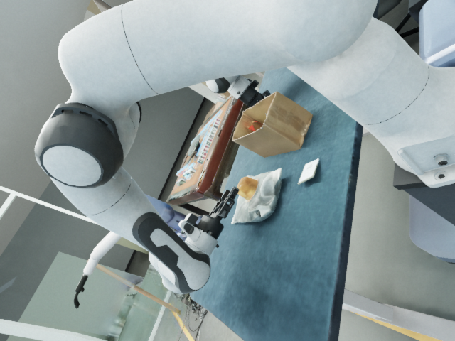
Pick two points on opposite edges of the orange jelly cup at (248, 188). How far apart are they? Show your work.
Actual span ≈ 6.6 cm
Endpoints: (238, 183), (255, 192)
Apparent span = √((255 − 238)² + (192 − 183)²) = 19 px
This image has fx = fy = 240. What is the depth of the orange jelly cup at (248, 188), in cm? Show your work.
Depth = focal length × actual span ÷ apparent span = 240 × 6.6 ÷ 19 = 83.4 cm
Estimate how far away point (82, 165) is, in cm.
29.2
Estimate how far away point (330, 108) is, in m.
0.721
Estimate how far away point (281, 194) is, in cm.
73.9
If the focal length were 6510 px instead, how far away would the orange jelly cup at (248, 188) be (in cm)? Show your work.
Depth = focal length × actual span ÷ apparent span = 6510 × 6.6 ÷ 19 = 2261.4 cm
